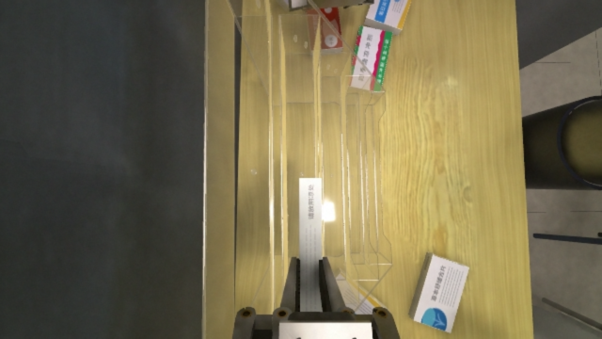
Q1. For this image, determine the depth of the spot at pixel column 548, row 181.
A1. roughly 0.480 m

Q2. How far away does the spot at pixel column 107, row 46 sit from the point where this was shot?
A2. roughly 0.136 m

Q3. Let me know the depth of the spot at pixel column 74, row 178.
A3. roughly 0.112 m

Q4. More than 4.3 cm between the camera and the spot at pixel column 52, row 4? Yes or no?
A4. yes

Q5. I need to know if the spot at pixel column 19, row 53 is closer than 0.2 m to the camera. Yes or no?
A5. yes

